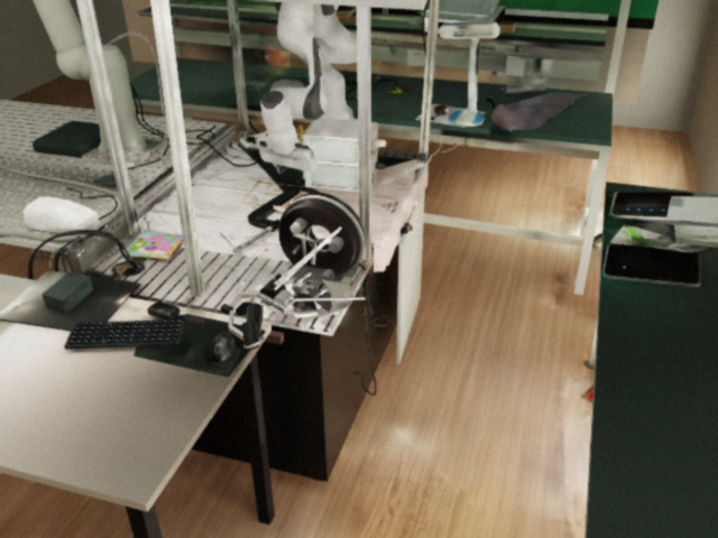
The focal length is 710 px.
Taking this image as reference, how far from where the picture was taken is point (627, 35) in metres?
3.264

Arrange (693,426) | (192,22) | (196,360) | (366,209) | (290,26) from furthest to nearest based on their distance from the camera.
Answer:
(192,22) > (290,26) > (366,209) > (196,360) > (693,426)

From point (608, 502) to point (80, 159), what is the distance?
213.1cm

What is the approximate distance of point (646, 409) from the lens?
5.149 ft

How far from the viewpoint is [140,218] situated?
235.9 centimetres

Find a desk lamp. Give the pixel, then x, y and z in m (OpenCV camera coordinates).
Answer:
(458, 29), at (0.402, -0.969, 2.893)

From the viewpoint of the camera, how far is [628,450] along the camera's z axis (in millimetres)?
1471

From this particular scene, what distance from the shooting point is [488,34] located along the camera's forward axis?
287.1cm

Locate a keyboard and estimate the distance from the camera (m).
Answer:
(110,336), 1.794 m

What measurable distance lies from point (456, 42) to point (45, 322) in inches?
84.78

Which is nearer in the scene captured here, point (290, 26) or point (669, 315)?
point (669, 315)

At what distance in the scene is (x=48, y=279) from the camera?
204.9 cm

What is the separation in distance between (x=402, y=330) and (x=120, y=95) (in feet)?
4.308

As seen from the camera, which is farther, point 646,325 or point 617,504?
point 646,325

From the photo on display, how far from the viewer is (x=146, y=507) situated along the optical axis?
1.387m

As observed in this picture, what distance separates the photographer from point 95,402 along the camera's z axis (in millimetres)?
1625

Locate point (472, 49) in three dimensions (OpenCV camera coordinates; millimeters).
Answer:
(468, -902, 2938)

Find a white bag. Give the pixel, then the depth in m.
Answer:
(37, 219), 2.113 m

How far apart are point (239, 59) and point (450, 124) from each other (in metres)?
0.914

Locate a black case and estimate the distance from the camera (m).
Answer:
(86, 138), 2.666 m

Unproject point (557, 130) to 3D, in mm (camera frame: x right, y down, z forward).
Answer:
(824, -577, 2976)
